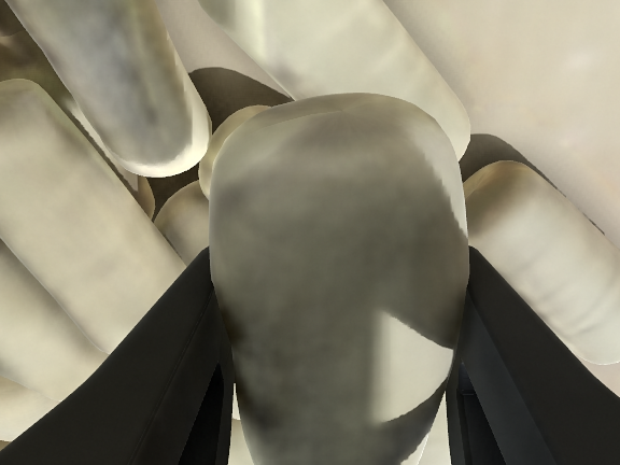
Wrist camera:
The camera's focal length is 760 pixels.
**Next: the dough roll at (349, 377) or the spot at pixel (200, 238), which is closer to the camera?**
The dough roll at (349, 377)

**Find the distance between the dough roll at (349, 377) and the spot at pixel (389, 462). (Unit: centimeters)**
About 2.1 centimeters

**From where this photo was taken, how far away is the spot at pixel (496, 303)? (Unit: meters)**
About 0.079 meters

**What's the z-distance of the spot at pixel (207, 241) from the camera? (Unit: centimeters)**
About 17.0 centimeters

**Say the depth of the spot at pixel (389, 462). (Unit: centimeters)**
About 9.9 centimeters

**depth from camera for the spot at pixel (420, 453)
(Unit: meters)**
About 0.103 meters

